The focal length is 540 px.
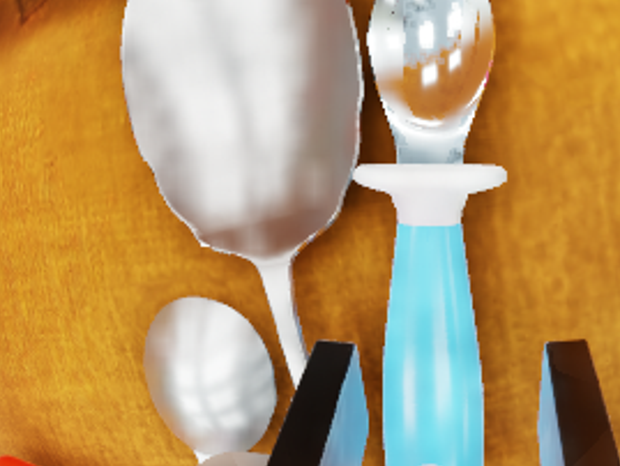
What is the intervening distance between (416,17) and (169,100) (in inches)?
2.54

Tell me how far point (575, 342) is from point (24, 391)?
18.0cm

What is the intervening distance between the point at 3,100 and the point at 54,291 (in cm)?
6.4

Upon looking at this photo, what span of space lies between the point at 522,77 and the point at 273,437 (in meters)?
0.12

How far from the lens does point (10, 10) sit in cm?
16.5

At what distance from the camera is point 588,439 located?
6.2 cm

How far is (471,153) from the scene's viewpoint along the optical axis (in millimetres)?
119

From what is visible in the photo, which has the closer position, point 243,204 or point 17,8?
point 243,204

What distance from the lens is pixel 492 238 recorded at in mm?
120

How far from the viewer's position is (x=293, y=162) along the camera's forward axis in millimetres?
128

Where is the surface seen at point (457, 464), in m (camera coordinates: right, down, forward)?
(0.031, 0.056, 0.118)

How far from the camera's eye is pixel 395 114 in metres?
0.12

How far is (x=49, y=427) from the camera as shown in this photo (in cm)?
17.6

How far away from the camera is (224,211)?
5.21 inches

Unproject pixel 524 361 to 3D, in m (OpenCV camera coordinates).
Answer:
(0.050, 0.033, 0.124)

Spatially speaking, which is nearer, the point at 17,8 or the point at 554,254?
the point at 554,254

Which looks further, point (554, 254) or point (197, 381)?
point (197, 381)
